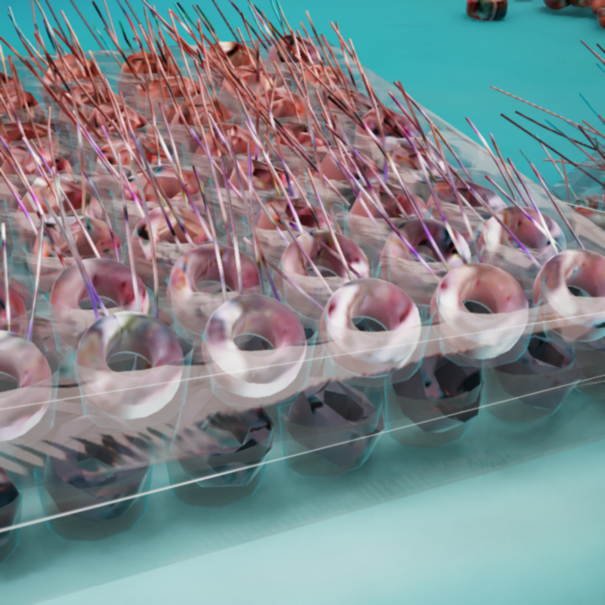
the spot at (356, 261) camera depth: 355 millimetres.
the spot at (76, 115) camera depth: 382 millimetres.
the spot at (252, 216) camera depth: 331 millimetres.
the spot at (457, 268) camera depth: 341 millimetres.
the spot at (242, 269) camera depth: 345 millimetres.
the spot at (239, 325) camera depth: 319 millimetres.
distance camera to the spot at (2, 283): 325 millimetres.
